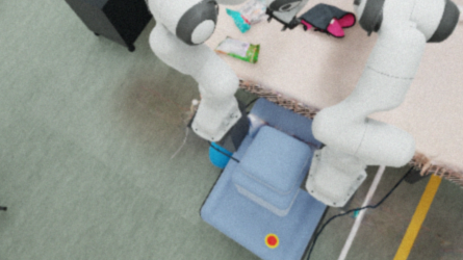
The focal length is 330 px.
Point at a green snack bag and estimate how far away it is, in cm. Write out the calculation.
Pixel: (245, 52)
Opposite edges: (218, 44), (257, 54)
Size in the image = sqrt((257 - 218)^2 + (54 - 44)^2) = 40 px
True size ≈ 18.6 cm
Distance from the camera = focal length * true size / size in the image = 330 * 18.6 / 40 = 153.5 cm
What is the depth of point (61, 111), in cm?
247.4
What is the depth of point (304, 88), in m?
1.371
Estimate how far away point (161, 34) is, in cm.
84.3
